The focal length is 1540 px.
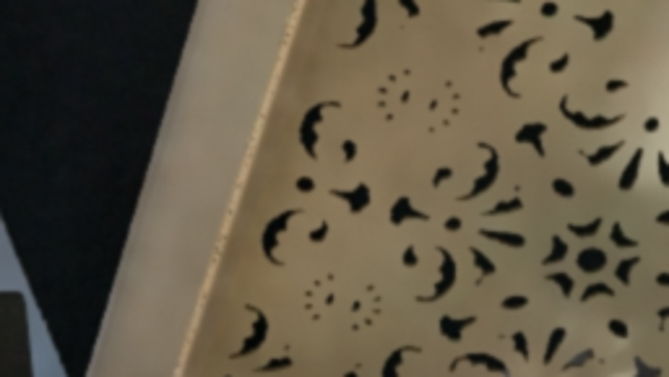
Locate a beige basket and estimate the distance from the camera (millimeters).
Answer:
(186,313), 284 millimeters

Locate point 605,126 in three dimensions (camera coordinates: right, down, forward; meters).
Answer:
(0.056, -0.013, 0.319)

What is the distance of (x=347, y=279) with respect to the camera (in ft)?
1.099

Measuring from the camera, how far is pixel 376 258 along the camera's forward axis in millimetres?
332

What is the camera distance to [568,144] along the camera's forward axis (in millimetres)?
320

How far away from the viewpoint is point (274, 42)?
0.258 metres

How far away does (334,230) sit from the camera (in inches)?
12.94

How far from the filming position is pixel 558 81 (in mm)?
313

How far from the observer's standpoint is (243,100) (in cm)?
26.3

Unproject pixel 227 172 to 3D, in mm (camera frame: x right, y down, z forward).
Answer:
(-18, -3, 270)

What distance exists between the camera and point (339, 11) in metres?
0.305
